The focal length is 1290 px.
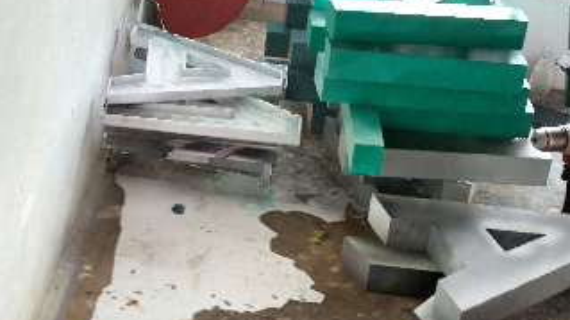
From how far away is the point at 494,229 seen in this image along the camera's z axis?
6.413 feet

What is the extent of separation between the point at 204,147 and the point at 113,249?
0.23 m

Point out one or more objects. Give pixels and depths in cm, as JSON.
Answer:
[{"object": "white letter", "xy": [488, 270], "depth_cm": 184.8}]

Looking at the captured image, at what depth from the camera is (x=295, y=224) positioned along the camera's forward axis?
6.900 feet

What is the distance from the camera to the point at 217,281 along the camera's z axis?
1933mm

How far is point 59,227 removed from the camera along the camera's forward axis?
6.283 feet

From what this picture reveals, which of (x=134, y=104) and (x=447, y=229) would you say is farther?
(x=134, y=104)

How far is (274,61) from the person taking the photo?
240.0 centimetres

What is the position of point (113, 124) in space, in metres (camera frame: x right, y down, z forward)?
(-0.272, -0.057, 2.061)

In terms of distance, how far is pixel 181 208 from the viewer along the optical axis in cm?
210.9

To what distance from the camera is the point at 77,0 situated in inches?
72.30

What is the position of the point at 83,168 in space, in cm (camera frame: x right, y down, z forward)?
(-32.3, 1.4, 207.5)

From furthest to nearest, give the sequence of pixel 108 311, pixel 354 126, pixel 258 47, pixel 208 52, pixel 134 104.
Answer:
pixel 258 47
pixel 208 52
pixel 134 104
pixel 354 126
pixel 108 311

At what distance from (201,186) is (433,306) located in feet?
1.69

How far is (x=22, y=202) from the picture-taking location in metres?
1.61

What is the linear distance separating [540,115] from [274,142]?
706 mm

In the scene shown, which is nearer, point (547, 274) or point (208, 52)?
point (547, 274)

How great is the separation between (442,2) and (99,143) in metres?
0.63
